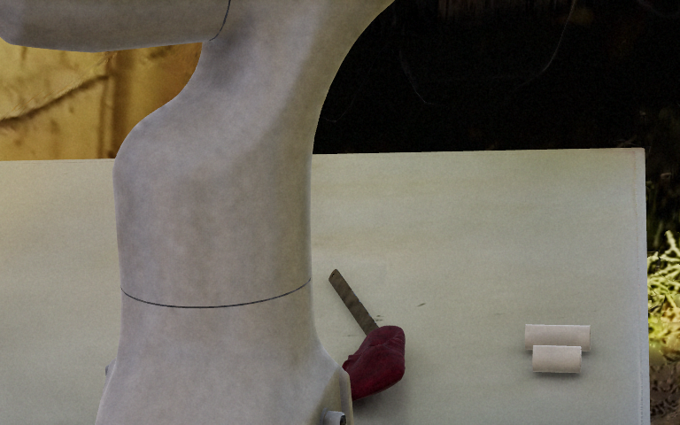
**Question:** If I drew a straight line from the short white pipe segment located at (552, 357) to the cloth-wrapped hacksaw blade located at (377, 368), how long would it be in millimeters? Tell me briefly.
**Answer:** 138 mm

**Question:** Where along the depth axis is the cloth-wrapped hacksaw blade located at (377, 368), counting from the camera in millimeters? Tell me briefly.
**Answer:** It's 1130 mm away.

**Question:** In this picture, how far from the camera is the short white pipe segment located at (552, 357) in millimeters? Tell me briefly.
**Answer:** 1182 mm, roughly.

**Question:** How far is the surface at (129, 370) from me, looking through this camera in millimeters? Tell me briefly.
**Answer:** The depth is 908 mm.

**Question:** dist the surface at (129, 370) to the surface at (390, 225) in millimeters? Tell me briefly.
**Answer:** Best guess: 721 mm.

